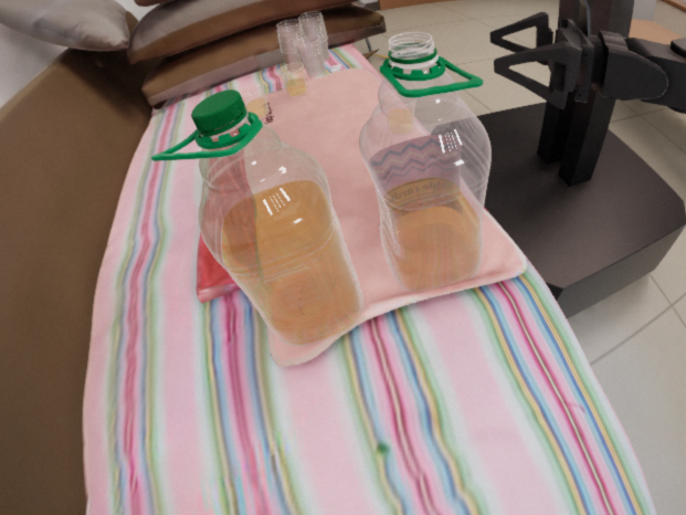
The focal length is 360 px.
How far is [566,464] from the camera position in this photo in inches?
10.68

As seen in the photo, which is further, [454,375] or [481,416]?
[454,375]

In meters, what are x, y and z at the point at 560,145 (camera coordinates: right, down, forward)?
(0.554, -0.285, 0.757)

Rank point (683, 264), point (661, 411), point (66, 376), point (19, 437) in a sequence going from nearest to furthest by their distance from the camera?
point (19, 437), point (66, 376), point (661, 411), point (683, 264)

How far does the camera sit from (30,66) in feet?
2.329

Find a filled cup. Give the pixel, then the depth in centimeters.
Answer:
(297, 88), 79.7 centimeters

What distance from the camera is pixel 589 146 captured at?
2.123 feet

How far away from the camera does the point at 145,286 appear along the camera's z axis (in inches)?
20.69

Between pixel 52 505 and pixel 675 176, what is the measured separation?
2031mm

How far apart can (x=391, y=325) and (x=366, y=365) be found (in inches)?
2.21

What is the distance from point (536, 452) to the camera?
28.9cm

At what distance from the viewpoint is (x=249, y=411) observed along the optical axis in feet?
1.244

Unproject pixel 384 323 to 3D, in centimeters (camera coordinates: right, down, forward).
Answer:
(5.0, 7.8, 41.4)

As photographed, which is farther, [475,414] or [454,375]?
[454,375]

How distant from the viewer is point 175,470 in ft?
1.123

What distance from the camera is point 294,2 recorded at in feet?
2.712

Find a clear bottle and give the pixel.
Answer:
(259, 176)

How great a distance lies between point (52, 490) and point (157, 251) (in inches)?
17.14

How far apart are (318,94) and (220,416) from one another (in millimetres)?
726
